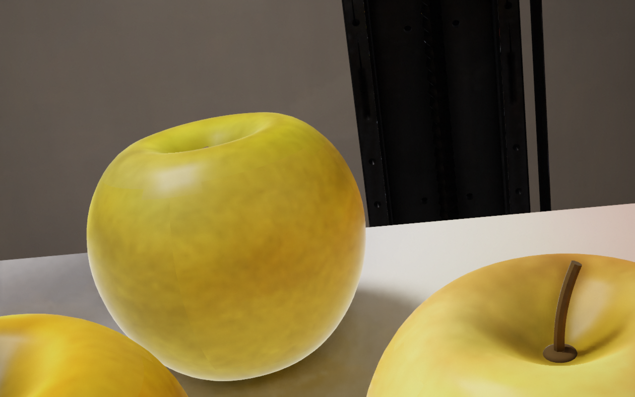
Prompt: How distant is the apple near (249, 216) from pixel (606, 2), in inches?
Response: 47.0 in

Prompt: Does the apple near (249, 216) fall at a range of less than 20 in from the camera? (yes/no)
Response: yes

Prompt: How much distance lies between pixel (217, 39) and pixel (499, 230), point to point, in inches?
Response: Somewhere around 42.8 in.

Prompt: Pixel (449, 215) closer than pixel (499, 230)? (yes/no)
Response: no

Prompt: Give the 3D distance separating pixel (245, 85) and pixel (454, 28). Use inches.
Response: Best guess: 23.8 in.

